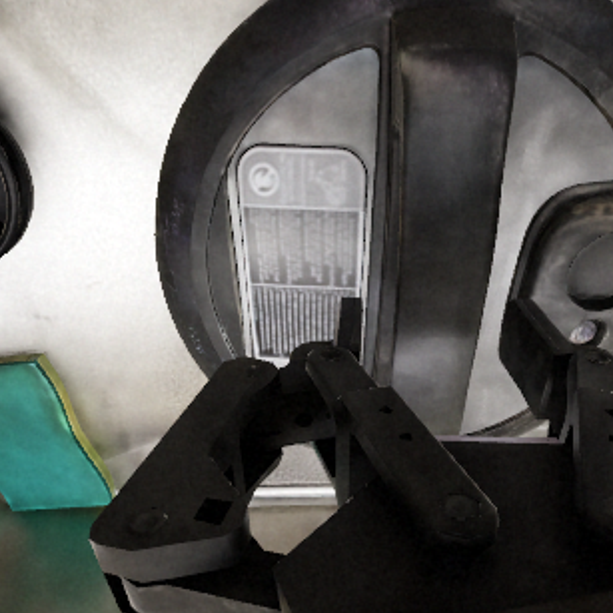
closest between the point at (430, 446) and the point at (140, 84):
point at (430, 446)
closest between the point at (260, 58) and the point at (274, 424):
point at (274, 424)
closest between the point at (476, 362) and the point at (562, 586):
point at (562, 586)
sensor-to-point at (342, 542) distance (millimetres):
76
